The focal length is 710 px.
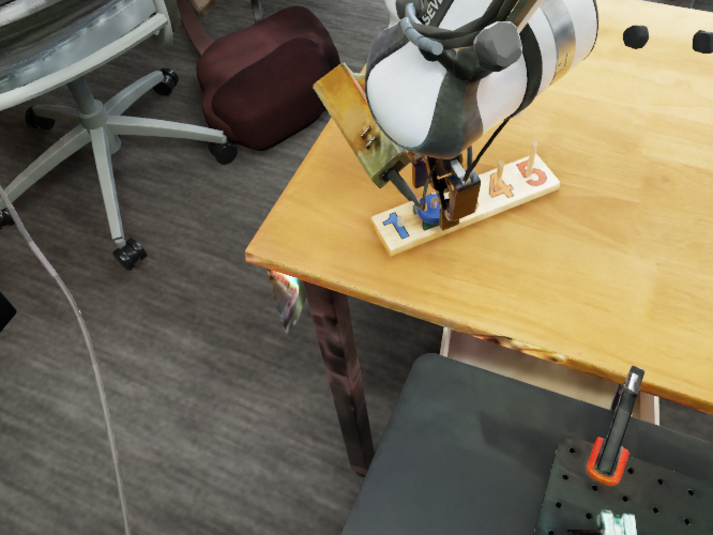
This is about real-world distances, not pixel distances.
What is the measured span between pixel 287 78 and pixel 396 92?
4.969ft

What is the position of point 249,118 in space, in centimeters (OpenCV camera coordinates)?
(-28.1, -39.4, 188.0)

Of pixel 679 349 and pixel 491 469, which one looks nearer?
pixel 491 469

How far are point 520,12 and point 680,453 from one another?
0.442m

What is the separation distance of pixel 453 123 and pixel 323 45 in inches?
67.44

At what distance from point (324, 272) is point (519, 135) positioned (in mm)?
307

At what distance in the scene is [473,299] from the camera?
75.0 cm

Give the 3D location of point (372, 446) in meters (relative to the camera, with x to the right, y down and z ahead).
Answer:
(0.030, 0.346, 1.373)

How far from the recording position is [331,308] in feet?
3.009

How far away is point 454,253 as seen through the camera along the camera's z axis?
78.7 centimetres

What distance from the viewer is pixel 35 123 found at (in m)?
2.112

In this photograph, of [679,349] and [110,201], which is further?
[110,201]

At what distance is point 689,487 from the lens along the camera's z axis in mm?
605

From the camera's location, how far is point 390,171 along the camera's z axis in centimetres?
60.7

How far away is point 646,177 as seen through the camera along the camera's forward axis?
0.827 metres

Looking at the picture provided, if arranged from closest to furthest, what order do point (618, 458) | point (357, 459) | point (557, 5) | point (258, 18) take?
point (557, 5), point (618, 458), point (357, 459), point (258, 18)

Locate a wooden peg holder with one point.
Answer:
[501,197]

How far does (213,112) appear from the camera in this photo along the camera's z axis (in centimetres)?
195.2
